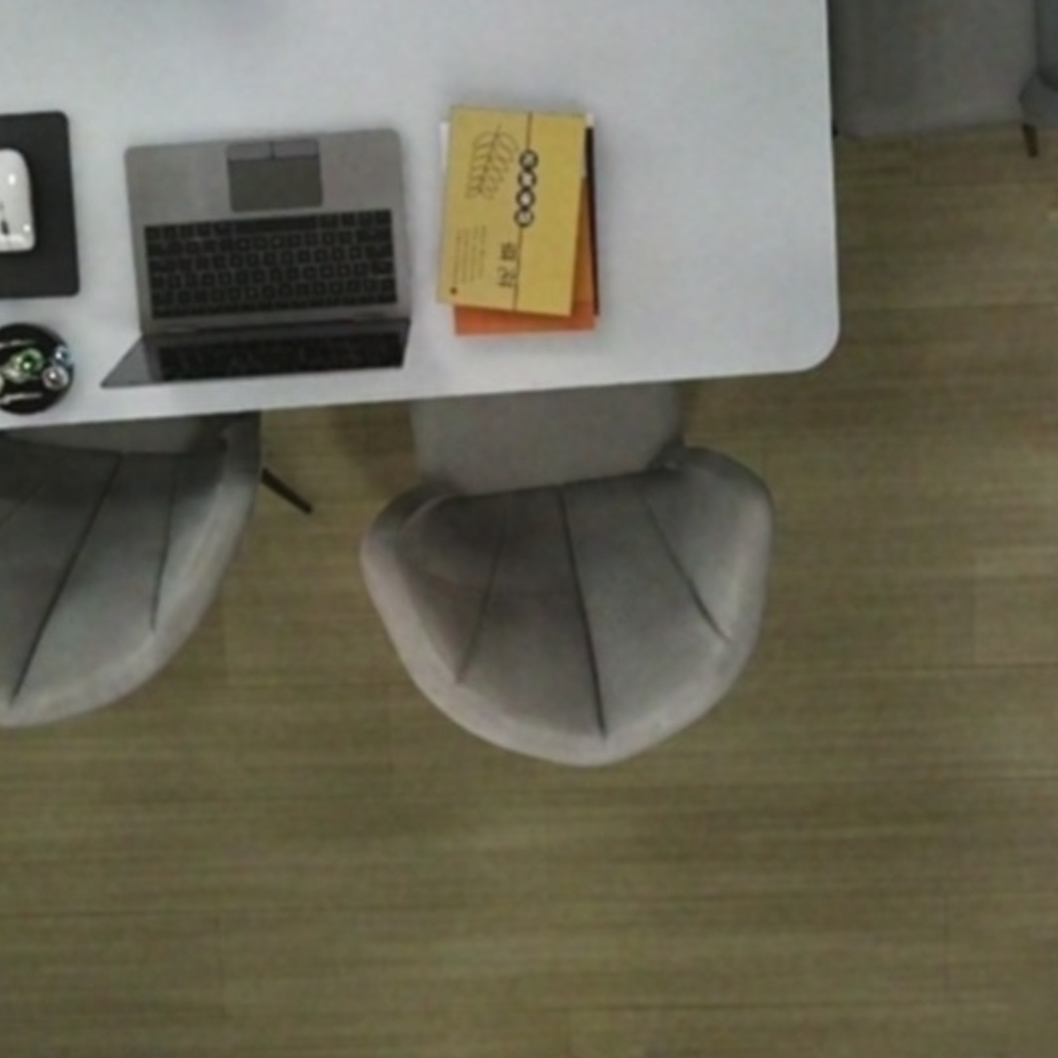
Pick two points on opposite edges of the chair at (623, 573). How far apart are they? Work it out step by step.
Actual size ≈ 43.4 cm
Edge pixels: (368, 592), (770, 563)
Apparent size = √((770 − 368)² + (592 − 563)²) = 403 px
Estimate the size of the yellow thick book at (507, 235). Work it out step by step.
Actual size ≈ 20.1 cm
Edge pixels: (502, 308), (518, 111)
Apparent size = √((518 − 502)² + (308 − 111)²) = 198 px
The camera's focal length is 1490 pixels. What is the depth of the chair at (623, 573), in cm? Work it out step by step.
Distance from the camera = focal length × actual size ÷ apparent size = 1490 × 43.4 ÷ 403 = 160.5 cm
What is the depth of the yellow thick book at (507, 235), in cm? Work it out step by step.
Distance from the camera = focal length × actual size ÷ apparent size = 1490 × 20.1 ÷ 198 = 151.3 cm
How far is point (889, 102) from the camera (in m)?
1.850
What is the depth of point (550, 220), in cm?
154.5
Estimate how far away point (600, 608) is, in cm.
169.5
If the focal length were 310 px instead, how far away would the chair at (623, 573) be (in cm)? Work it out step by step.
Distance from the camera = focal length × actual size ÷ apparent size = 310 × 43.4 ÷ 403 = 33.4 cm
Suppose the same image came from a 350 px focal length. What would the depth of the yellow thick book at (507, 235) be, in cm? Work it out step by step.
Distance from the camera = focal length × actual size ÷ apparent size = 350 × 20.1 ÷ 198 = 35.5 cm
